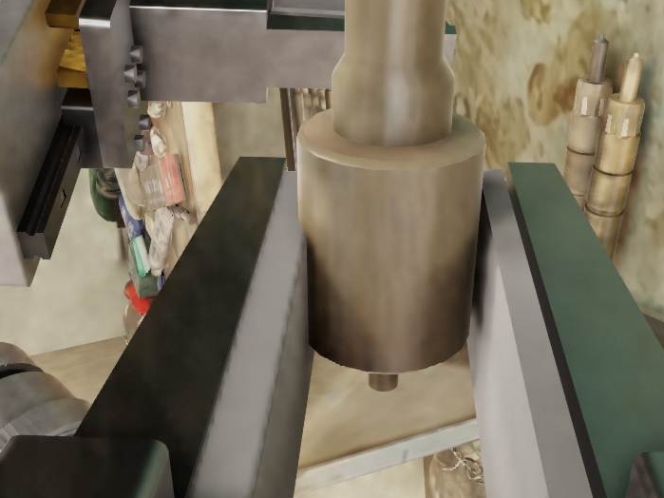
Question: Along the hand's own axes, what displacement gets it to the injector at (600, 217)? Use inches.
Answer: Shift 3.7 in to the right, 5.3 in down and 11.4 in forward.

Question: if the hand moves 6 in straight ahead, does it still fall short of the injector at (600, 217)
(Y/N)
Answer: Y

